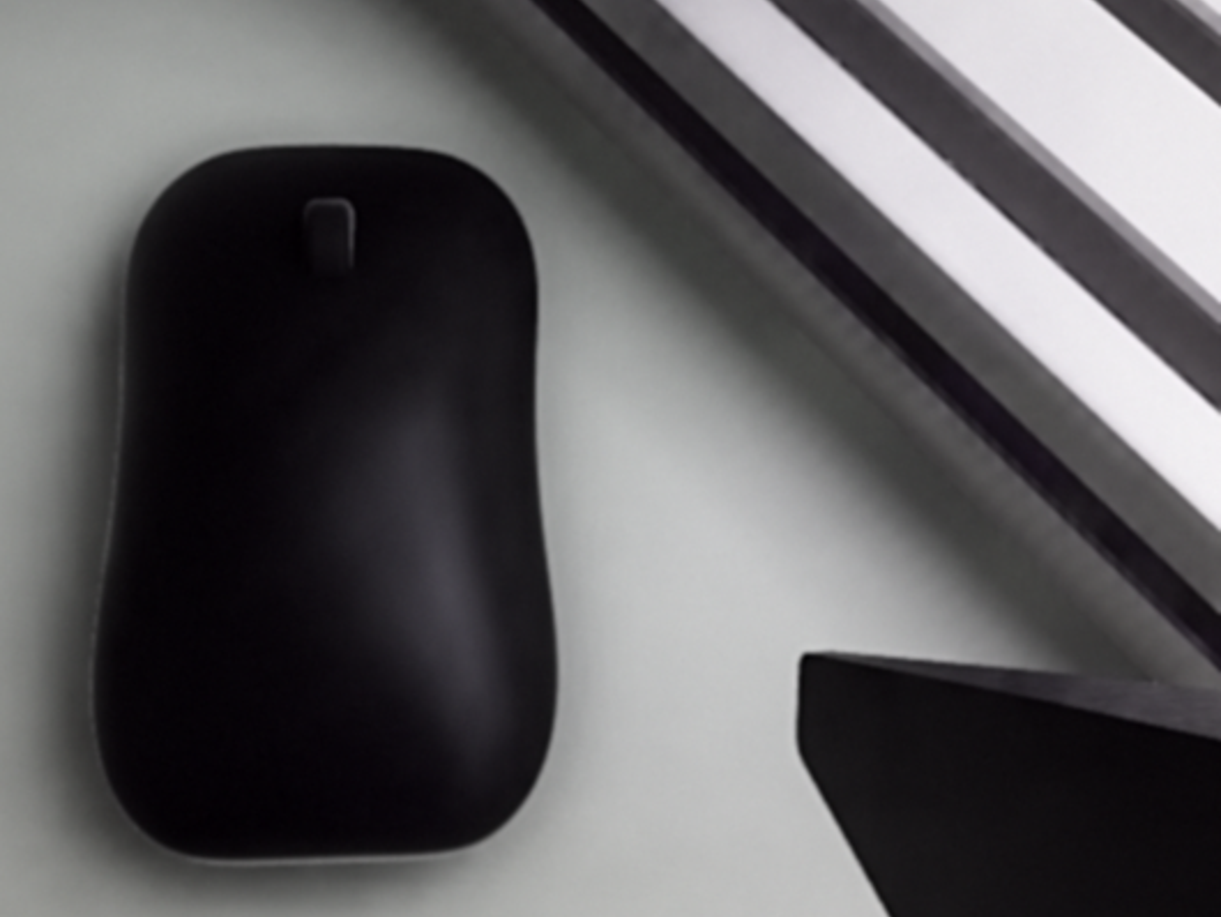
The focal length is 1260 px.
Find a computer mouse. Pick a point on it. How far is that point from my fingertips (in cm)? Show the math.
Where the fingertips would meet: pixel (326, 724), depth ≈ 11.5 cm
Computer mouse: pixel (275, 715), depth ≈ 15.8 cm
Ahead = object depth - fingertip depth = 15.8 - 11.5 = 4.3 cm
Right of the fingertips ≈ -1.2 cm
Down from the fingertips ≈ 0.8 cm
Straight-line distance = √(ahead² + right² + down²) = √(4.3² + (-1.2)² + 0.8²) = 4.5 cm
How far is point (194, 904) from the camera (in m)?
0.179
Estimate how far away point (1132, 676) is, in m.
0.198
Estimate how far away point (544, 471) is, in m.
0.205
